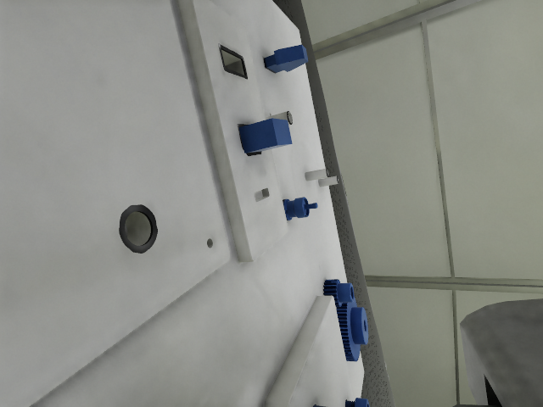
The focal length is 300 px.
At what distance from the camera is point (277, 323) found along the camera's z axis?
165mm

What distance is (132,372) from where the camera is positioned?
0.082 m

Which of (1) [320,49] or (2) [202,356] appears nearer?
(2) [202,356]

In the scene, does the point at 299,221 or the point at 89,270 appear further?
the point at 299,221

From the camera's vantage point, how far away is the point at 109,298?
69 mm

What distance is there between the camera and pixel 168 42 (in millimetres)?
102

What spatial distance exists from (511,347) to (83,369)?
0.418 feet

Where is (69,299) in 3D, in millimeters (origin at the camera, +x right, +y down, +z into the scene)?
(-41, 20, 62)

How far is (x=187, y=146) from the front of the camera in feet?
0.340

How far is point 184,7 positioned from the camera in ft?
0.400

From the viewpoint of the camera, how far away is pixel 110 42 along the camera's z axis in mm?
80

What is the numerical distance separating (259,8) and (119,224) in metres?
0.198

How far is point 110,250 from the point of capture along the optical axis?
7.2 cm

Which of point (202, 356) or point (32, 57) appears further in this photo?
point (202, 356)

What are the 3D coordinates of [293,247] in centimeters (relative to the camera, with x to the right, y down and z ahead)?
(1.4, 2.9, 20.4)

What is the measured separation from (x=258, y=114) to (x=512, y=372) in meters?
0.145

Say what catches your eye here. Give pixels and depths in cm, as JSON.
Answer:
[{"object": "small blue cylinder", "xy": [303, 207], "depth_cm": 19.0}, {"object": "blue rectangular block", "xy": [264, 132], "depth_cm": 13.6}, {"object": "small blue block", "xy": [294, 60], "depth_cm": 19.8}]
